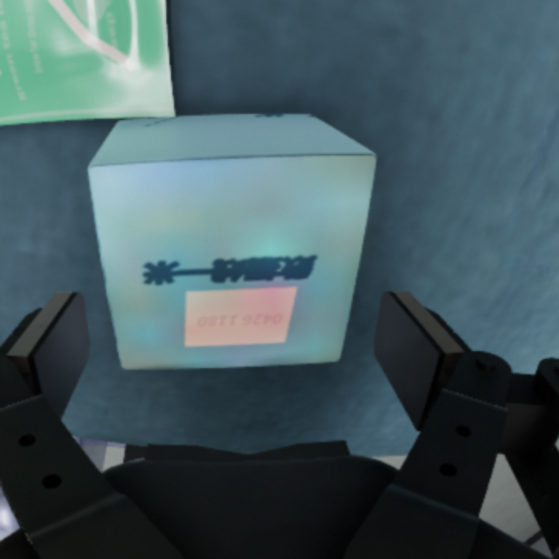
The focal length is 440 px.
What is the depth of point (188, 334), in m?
0.134
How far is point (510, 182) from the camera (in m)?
0.173
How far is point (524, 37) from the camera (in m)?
0.136
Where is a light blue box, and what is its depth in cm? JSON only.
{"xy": [176, 202], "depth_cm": 11.0}
